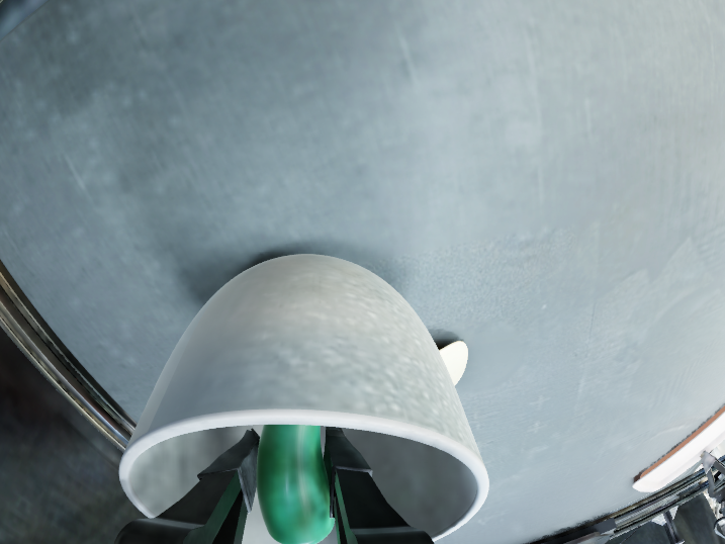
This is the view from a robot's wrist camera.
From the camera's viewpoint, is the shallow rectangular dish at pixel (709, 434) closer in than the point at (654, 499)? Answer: Yes
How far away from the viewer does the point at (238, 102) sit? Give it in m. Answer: I'd estimate 0.140 m.
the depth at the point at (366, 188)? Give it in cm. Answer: Around 16.6 cm.
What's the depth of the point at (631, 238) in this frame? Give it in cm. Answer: 18.9 cm, roughly.
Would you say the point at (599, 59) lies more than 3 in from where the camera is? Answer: Yes
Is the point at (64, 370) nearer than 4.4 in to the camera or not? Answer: No
